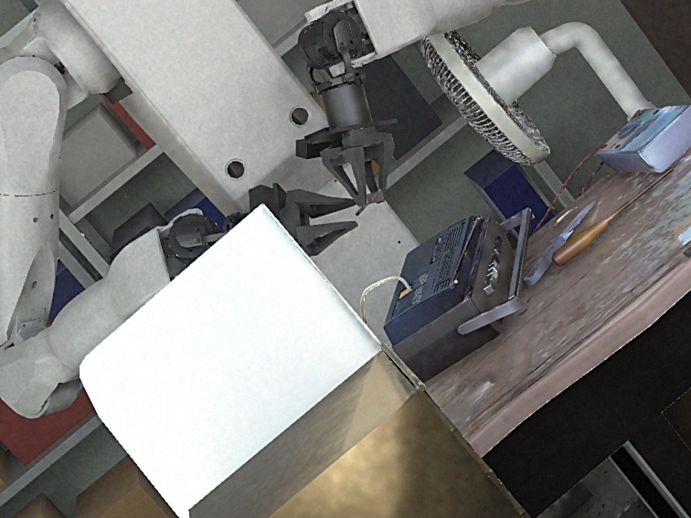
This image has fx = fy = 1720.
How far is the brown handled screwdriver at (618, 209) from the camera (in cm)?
221.3
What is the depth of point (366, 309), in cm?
258.4
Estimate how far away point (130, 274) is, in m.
2.344
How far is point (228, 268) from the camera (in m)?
1.734
